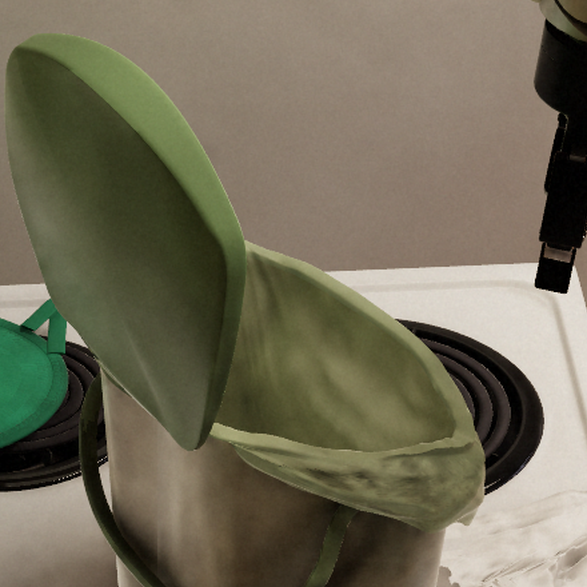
Distance from the surface at (356, 520) to the surface at (306, 358), in m?
Answer:
approx. 0.19 metres
Estimate the camera's range to the surface at (188, 464). (in m)
Answer:
approx. 2.64 metres
Estimate the camera's range to the surface at (356, 520). (in m)
Answer:
approx. 2.64 metres
depth from camera for the surface at (26, 510)
(in m)
Answer:
approx. 2.92 metres
what is distance of the surface at (172, 435) to the camera
(in m)
Answer:
approx. 2.59 metres
Is the distance from the camera to the surface at (535, 406) smaller than the distance from the camera to the surface at (250, 444)?
Answer:
no
